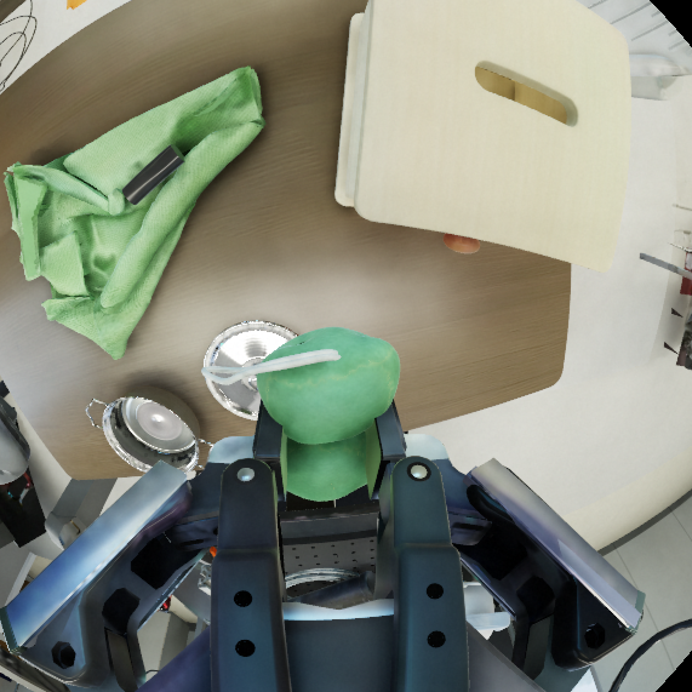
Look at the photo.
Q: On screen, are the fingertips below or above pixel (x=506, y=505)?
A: above
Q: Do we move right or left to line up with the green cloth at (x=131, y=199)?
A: left
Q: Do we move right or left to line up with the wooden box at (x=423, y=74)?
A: right
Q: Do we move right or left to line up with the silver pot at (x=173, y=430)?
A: left
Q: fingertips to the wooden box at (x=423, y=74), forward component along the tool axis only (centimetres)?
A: 4.7 cm
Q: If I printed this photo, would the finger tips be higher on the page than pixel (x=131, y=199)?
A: no
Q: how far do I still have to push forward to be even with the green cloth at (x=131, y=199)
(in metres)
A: 0.120 m
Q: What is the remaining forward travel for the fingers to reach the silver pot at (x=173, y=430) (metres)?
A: 0.127 m
